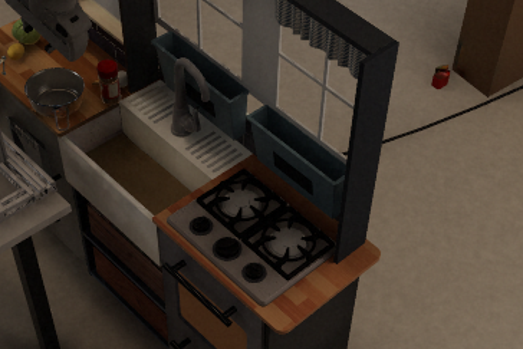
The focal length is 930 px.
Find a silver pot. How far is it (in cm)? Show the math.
Location: (66, 88)
Opposite edges: (27, 81), (78, 106)
Size in pixels = sqrt((78 - 27)^2 + (106 - 81)^2) = 57 px
True size ≈ 13.0 cm
Depth = focal length * true size / size in pixels = 930 * 13.0 / 57 = 212.1 cm
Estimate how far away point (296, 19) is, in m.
1.653
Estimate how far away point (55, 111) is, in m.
2.005
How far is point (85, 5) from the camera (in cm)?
211.5
